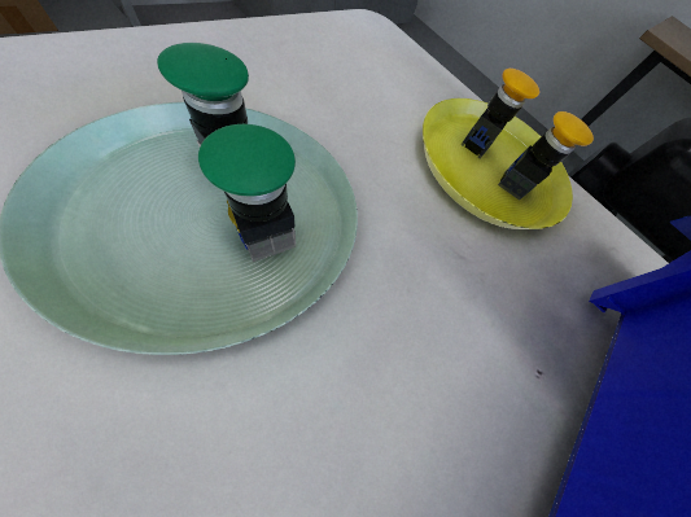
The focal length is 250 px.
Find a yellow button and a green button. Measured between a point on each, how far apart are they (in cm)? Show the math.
Yellow button: pixel (490, 130), depth ≈ 26.5 cm
Green button: pixel (196, 71), depth ≈ 12.5 cm
Gap in the image plane ≈ 21.0 cm
Depth gap = 26.5 - 12.5 = 14.0 cm
Distance = sqrt(gap in the image plane^2 + depth gap^2) = sqrt(21.0^2 + 14.0^2) = 25.2 cm
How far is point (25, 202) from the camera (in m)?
0.138
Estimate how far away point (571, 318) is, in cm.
23.3
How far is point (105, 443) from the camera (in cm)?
11.9
